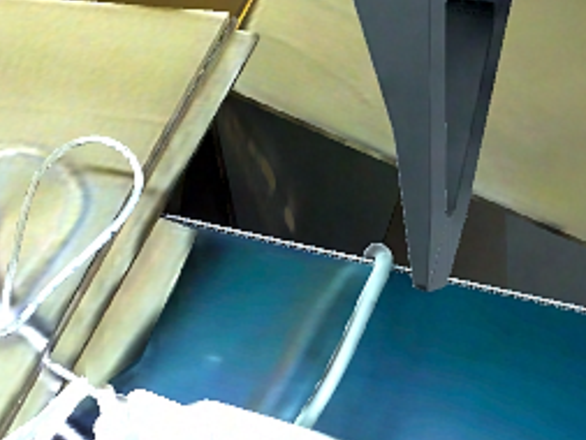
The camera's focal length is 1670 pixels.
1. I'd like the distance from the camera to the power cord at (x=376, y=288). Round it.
61 cm
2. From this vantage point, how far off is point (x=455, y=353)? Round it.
60 cm
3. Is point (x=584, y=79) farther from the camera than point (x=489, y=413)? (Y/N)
Y
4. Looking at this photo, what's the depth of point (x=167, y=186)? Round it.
66 cm
